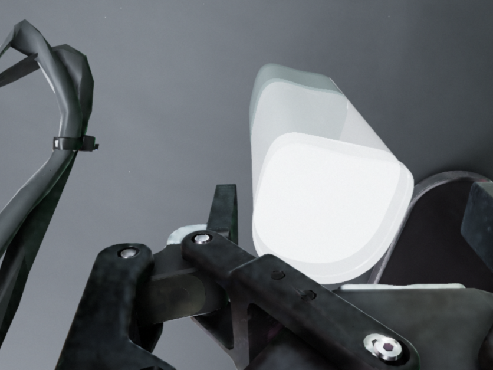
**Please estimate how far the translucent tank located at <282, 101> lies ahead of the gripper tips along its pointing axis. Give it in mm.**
approx. 115 mm

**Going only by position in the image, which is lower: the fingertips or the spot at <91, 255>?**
the spot at <91, 255>

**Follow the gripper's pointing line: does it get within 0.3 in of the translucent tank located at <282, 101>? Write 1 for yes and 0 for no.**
0

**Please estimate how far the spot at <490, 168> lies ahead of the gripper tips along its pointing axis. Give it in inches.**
approx. 10.0 in

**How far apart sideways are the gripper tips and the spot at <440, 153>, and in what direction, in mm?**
right 149 mm

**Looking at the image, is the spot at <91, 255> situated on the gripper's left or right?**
left

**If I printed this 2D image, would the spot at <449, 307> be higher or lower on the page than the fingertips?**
lower

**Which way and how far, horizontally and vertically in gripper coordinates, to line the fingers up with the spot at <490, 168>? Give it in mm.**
right 204 mm; down 90 mm

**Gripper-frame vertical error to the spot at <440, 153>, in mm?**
down 73 mm

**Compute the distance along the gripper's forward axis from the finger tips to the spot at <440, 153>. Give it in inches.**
approx. 10.0 in

